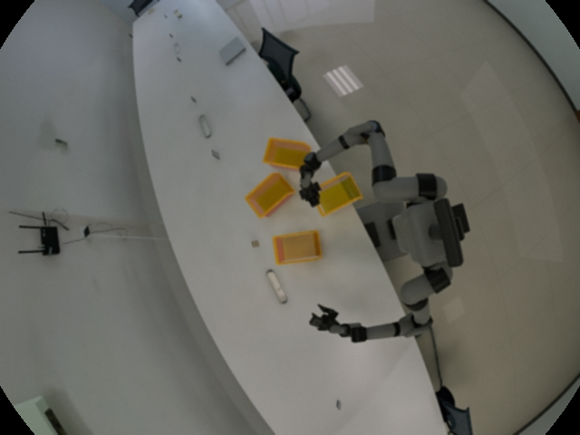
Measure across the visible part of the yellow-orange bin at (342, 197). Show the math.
Real size ≈ 15.0 cm
Opposite edges: (329, 180), (342, 207)
Size in pixels = sqrt((342 - 329)^2 + (207 - 180)^2) = 30 px
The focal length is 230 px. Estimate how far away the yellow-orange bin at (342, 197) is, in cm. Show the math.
Depth = focal length * real size / size in pixels = 230 * 15.0 / 30 = 115.0 cm
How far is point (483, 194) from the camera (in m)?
1.67
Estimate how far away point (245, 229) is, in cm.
135.7
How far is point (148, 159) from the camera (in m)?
1.60
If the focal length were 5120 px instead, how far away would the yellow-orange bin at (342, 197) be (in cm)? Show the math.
Depth = focal length * real size / size in pixels = 5120 * 15.0 / 30 = 2560.0 cm
